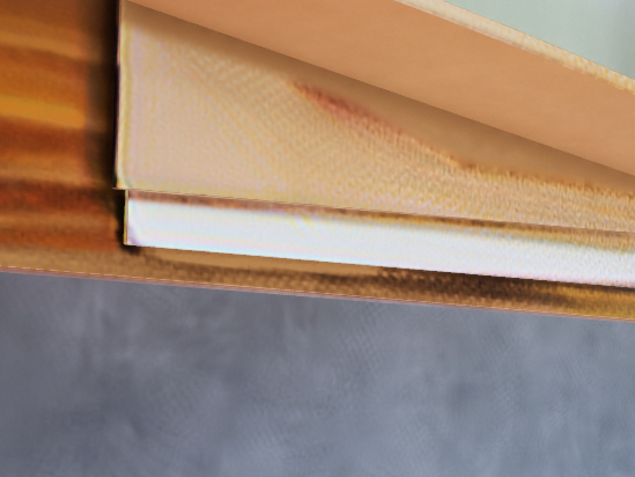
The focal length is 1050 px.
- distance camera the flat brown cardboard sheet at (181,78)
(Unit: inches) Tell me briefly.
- 12.3 in, roughly.
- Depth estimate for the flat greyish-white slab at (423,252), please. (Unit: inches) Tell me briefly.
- Maybe 14.7 in.
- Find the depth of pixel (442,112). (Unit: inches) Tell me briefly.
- Roughly 14.9 in from the viewpoint.
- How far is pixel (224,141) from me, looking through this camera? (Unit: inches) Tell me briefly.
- Somewhere near 12.7 in.
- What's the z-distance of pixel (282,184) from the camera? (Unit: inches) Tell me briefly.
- I'd estimate 13.1 in.
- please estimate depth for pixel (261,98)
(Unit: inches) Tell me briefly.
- Somewhere near 13.0 in.
